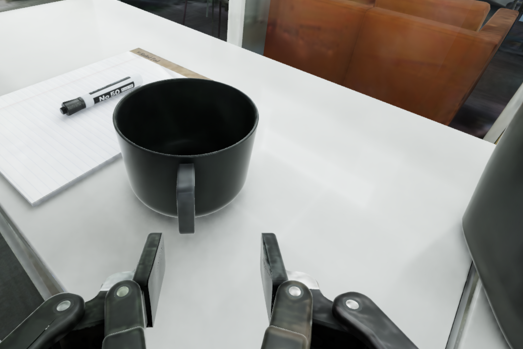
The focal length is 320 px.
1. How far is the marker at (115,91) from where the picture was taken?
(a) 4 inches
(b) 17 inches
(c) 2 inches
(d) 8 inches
(b)
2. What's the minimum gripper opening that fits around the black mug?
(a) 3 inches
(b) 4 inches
(b)
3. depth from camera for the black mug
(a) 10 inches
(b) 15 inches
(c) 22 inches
(b)
